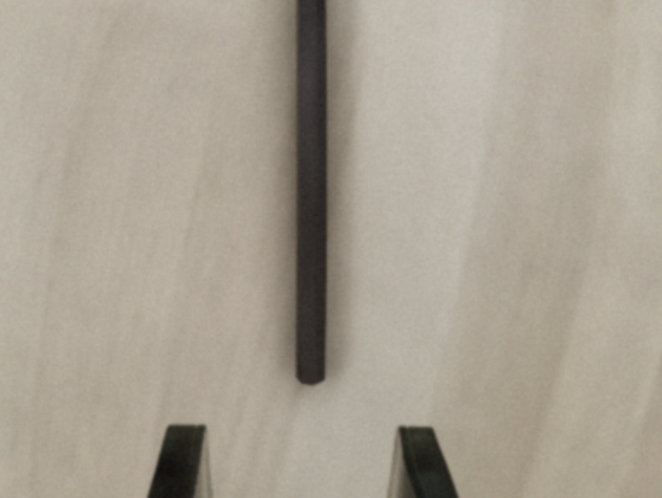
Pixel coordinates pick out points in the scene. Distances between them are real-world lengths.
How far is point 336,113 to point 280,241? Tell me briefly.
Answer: About 4.2 centimetres apart.
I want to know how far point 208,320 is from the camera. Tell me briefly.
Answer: Depth: 16.7 centimetres.
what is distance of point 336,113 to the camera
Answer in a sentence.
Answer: Its depth is about 16.5 centimetres.
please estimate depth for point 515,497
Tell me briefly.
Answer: Somewhere near 17.8 centimetres.
